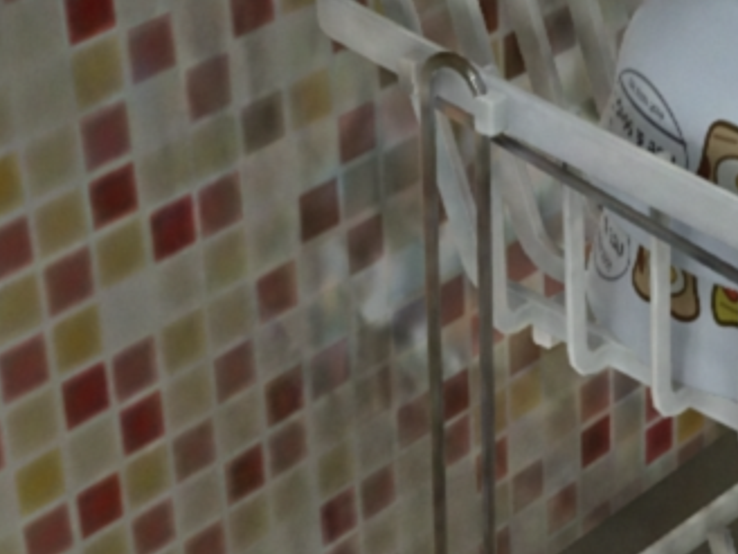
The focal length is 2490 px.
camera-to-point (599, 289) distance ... 0.720 meters.
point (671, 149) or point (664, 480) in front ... Point (671, 149).
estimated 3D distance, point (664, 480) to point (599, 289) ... 0.554 meters.
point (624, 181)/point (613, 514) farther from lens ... Point (613, 514).
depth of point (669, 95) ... 0.668 meters.
